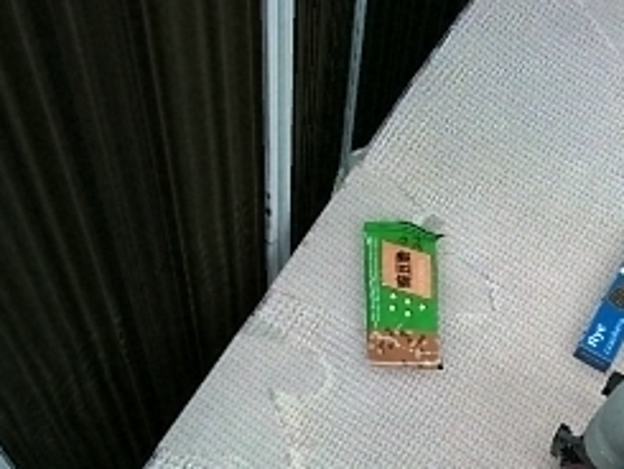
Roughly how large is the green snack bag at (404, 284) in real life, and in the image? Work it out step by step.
True span ≈ 20.7 cm
Opposite edges: (404, 222), (404, 366)
Span in the image = 366 - 222 = 144 px
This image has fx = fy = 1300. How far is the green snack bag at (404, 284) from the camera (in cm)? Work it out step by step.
Depth = focal length × true span / span in the image = 1300 × 20.7 / 144 = 186.9 cm
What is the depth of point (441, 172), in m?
1.86
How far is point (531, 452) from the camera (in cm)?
169.7
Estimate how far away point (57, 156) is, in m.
1.20
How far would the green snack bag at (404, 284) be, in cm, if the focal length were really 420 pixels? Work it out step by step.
Depth = focal length × true span / span in the image = 420 × 20.7 / 144 = 60.4 cm
